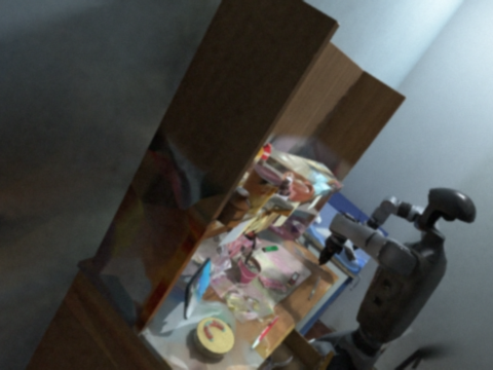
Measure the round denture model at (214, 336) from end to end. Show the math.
Actual span ~ 8.1 cm
Endpoints: (214, 317), (214, 357)
Span in pixels = 357 - 317 = 40 px
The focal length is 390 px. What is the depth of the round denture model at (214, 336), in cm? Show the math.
Depth = focal length * actual span / span in pixels = 390 * 8.1 / 40 = 79.0 cm
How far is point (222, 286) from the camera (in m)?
1.00
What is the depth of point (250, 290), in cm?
105.0
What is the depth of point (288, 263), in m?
1.29
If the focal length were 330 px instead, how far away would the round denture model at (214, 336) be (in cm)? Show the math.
Depth = focal length * actual span / span in pixels = 330 * 8.1 / 40 = 66.8 cm
